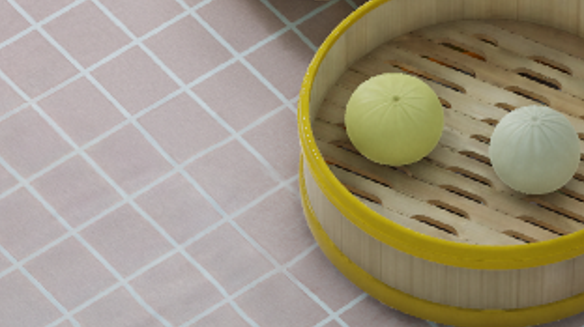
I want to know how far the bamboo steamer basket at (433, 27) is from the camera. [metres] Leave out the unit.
2.92

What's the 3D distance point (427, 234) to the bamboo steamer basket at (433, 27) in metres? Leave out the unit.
0.16

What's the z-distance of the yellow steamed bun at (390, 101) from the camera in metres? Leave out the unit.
2.83

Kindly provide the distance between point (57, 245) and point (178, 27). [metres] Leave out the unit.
0.18

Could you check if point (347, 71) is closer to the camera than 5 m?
yes

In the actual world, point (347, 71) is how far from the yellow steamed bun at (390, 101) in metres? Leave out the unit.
0.07

